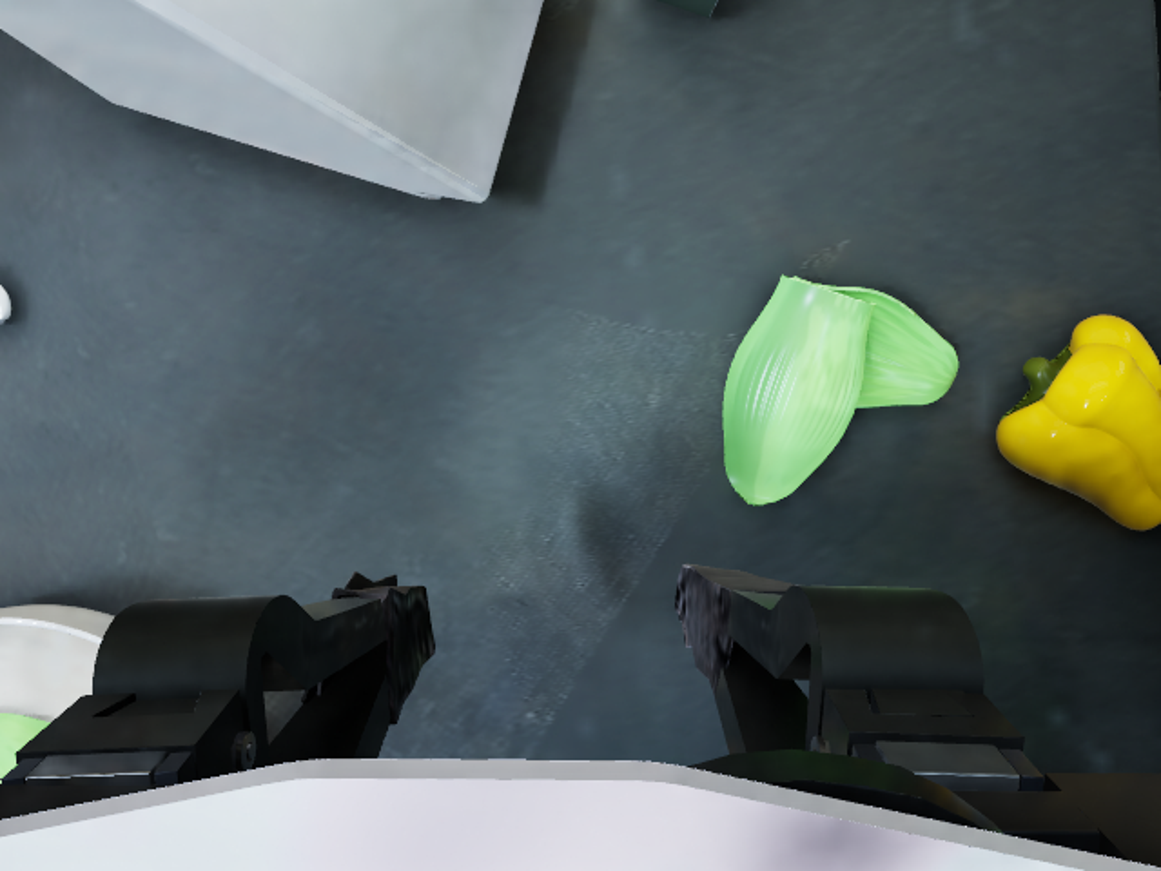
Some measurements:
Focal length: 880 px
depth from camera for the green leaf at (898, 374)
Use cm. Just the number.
25.3

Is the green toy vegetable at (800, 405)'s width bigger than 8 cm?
nope

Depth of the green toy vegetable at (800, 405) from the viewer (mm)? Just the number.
243

